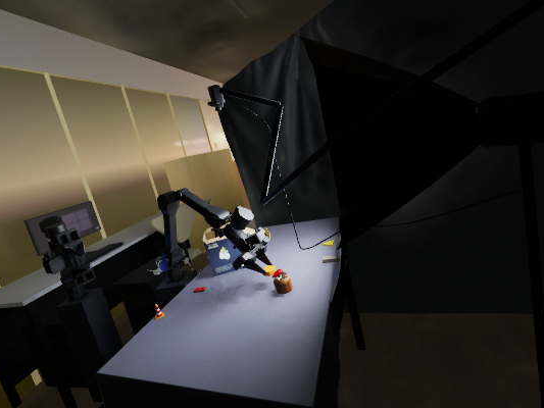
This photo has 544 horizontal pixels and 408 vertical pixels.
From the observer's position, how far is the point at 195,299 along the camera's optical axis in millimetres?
1048

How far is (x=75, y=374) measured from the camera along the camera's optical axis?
6.046 ft

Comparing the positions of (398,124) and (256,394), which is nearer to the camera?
(256,394)

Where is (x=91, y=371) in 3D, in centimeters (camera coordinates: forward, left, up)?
(134.4, 84.7, -78.7)

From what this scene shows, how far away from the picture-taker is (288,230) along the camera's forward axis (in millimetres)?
1605

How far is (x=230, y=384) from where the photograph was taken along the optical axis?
2.053 feet

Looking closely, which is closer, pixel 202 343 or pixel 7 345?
pixel 202 343

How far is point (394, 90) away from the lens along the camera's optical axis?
956 millimetres

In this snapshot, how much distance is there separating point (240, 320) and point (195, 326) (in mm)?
141

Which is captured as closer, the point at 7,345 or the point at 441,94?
the point at 441,94

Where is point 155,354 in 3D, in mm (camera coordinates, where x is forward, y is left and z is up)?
(781, 313, -404)

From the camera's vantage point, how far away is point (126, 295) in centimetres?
176.6

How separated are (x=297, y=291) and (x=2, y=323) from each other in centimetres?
202.0

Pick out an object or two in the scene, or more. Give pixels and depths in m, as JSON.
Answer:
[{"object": "brown chocolate cake", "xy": [284, 284], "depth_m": 0.939}]

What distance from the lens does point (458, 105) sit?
33.22 inches

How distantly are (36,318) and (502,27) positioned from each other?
7.051 feet

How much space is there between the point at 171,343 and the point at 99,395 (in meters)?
0.936

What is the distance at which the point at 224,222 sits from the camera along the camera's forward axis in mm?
1007
